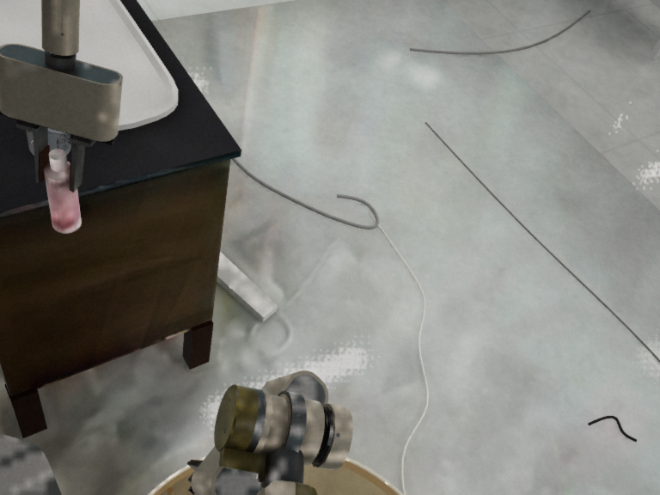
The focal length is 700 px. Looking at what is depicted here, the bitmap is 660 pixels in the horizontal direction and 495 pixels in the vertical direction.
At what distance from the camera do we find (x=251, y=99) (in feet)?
8.630

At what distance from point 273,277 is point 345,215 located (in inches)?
14.48

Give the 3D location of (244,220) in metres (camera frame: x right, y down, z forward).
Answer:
(-0.270, -0.086, 2.250)

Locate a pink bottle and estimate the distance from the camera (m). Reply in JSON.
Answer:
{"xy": [58, 209], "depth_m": 1.029}

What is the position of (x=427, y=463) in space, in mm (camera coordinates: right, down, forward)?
(256, 567, 1837)

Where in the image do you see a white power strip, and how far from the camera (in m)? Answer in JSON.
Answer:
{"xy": [241, 285], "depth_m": 2.052}

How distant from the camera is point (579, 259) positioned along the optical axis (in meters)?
2.425

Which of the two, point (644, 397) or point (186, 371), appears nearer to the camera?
point (186, 371)

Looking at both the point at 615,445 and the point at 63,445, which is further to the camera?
the point at 615,445

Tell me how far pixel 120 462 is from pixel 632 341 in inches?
62.31

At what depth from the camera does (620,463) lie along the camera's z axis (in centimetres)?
194.1

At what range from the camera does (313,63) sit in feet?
9.339

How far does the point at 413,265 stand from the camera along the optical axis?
2263 millimetres

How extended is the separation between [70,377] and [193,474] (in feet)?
3.960

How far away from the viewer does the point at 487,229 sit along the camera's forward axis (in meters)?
2.433

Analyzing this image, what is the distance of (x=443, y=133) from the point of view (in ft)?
8.937

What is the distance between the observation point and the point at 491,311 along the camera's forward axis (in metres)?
2.204

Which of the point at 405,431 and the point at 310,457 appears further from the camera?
the point at 405,431

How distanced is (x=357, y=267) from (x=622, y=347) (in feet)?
2.918
